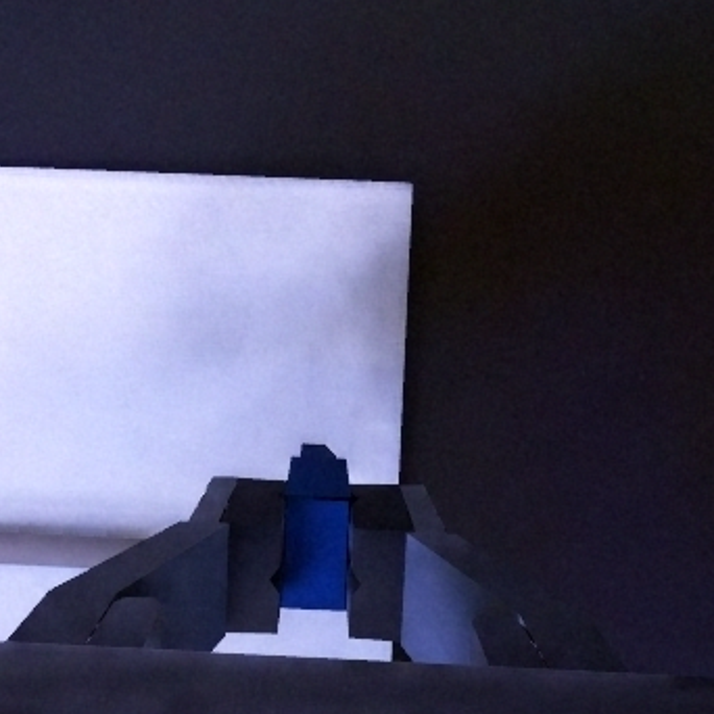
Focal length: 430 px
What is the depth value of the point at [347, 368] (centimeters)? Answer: 13.3
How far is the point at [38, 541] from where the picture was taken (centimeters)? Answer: 13.1
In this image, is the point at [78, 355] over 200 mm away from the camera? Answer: no
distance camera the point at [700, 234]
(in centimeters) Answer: 14.1
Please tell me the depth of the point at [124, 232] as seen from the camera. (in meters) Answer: 0.119
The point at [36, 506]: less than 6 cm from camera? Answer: no
